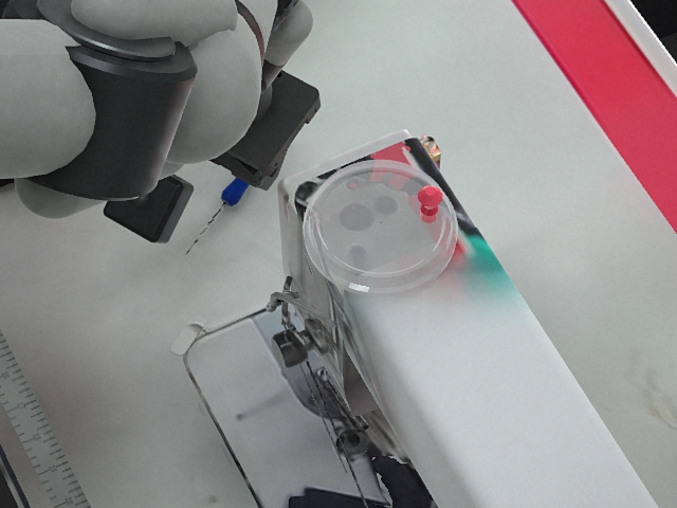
Point (127,204) sits 4 ft from the camera.
Measured from the camera, point (63,2) is 3 ft away.
The distance between the lens and the blue handled awl seen at (227,196) is 5 ft.
From the viewpoint of this photo, point (4,355) is 5 ft away.
Point (637,219) appears at a camera distance of 5 ft.
